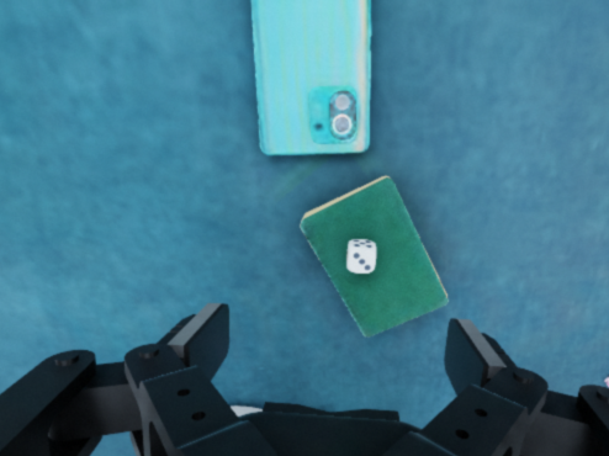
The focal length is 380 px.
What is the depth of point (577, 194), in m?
0.266
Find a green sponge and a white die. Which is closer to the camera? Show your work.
Green sponge: at (388, 292), depth ≈ 26.4 cm
White die: at (355, 260), depth ≈ 23.5 cm
Compare the depths: 23.5 < 26.4
Closer: white die
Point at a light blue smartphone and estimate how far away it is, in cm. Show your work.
Location: (306, 57)
Opposite edges: (255, 77), (370, 77)
Size in pixels = 370 - 255 = 115 px
True size ≈ 7.0 cm
Depth = focal length * true size / size in pixels = 380 * 7.0 / 115 = 23.1 cm
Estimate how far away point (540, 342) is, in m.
0.314
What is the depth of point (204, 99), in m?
0.241
